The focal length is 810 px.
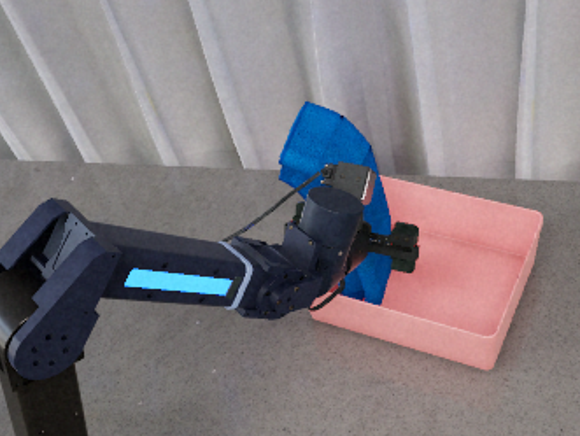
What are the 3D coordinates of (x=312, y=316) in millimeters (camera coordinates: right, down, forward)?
(35, 149, 1230)

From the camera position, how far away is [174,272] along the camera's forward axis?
711 mm

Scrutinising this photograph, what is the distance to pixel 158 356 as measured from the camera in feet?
4.115

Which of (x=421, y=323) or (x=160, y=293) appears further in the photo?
(x=421, y=323)

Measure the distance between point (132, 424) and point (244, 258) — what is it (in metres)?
0.507

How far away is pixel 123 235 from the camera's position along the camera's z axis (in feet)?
2.268

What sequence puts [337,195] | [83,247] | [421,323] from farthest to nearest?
[421,323] > [337,195] > [83,247]

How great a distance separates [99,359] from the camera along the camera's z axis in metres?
1.274

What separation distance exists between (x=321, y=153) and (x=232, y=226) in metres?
0.443

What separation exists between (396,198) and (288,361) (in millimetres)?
312

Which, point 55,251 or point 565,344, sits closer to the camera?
point 55,251

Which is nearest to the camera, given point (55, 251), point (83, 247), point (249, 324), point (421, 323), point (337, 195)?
point (83, 247)

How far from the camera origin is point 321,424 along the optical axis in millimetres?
1116

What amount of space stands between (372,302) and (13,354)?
0.624 meters

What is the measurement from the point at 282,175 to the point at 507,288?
1.365 feet

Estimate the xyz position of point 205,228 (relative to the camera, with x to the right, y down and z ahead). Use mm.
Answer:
(-141, 19, 1415)

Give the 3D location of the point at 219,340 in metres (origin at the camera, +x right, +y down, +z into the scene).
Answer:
(-0.105, 0.187, 1.250)

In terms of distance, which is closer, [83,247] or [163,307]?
[83,247]

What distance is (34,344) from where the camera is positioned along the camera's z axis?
630 millimetres

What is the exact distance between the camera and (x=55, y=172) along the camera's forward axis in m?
1.592

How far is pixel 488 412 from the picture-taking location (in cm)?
107.2

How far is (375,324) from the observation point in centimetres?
115.3

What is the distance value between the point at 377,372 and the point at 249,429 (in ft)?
0.645
